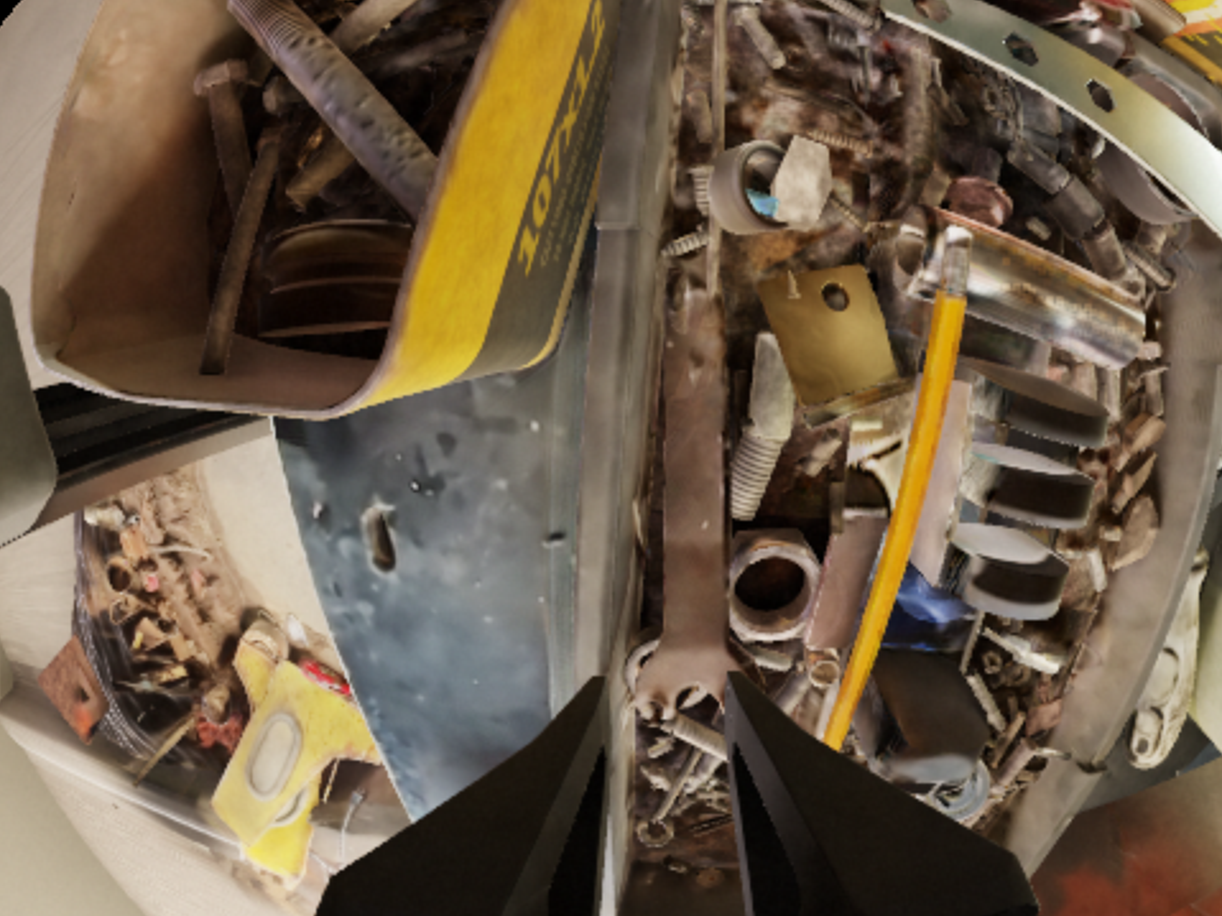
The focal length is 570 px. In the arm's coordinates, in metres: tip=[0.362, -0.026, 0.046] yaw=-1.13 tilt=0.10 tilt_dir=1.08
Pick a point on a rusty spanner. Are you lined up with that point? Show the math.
Rusty spanner: pixel (695, 435)
Spot straight below the gripper: (674, 582)
Offset right in the picture ~ 0.007 m
Offset up in the picture ~ 0.043 m
Picture right, in the arm's axes = (cos(yaw), sin(yaw)) = (cos(-1.13), sin(-1.13)) = (0.427, -0.904)
Picture up, in the arm's axes = (-sin(yaw), cos(yaw)) = (0.904, 0.427)
Move = offset right * picture right + offset up * picture up = 0.007 * (0.427, -0.904) + 0.043 * (0.904, 0.427) = (0.042, 0.012) m
Target = tip + move = (0.362, -0.026) + (0.042, 0.012) = (0.404, -0.014) m
Distance to move = sqrt(0.042**2 + 0.012**2) = 0.044 m
Lined up (within 0.02 m)? 0.044 >= 0.02, so no
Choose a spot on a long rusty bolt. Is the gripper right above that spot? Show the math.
Long rusty bolt: pixel (340, 103)
Spot straight below the gripper: (674, 582)
Offset right in the picture ~ -0.077 m
Offset up in the picture ~ 0.144 m
Picture right, in the arm's axes = (cos(yaw), sin(yaw)) = (cos(-1.13), sin(-1.13)) = (0.427, -0.904)
Picture up, in the arm's axes = (-sin(yaw), cos(yaw)) = (0.904, 0.427)
Move = offset right * picture right + offset up * picture up = -0.077 * (0.427, -0.904) + 0.144 * (0.904, 0.427) = (0.097, 0.131) m
Target = tip + move = (0.362, -0.026) + (0.097, 0.131) = (0.459, 0.105) m
Distance to move = sqrt(0.097**2 + 0.131**2) = 0.163 m
Lined up (within 0.02 m)? 0.163 >= 0.02, so no
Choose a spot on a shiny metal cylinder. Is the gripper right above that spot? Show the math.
Shiny metal cylinder: pixel (1047, 287)
Spot straight below the gripper: (674, 582)
Offset right in the picture ~ 0.107 m
Offset up in the picture ~ 0.091 m
Picture right, in the arm's axes = (cos(yaw), sin(yaw)) = (cos(-1.13), sin(-1.13)) = (0.427, -0.904)
Picture up, in the arm's axes = (-sin(yaw), cos(yaw)) = (0.904, 0.427)
Move = offset right * picture right + offset up * picture up = 0.107 * (0.427, -0.904) + 0.091 * (0.904, 0.427) = (0.128, -0.058) m
Target = tip + move = (0.362, -0.026) + (0.128, -0.058) = (0.490, -0.084) m
Distance to move = sqrt(0.128**2 + (-0.058)**2) = 0.141 m
Lined up (within 0.02 m)? 0.141 >= 0.02, so no
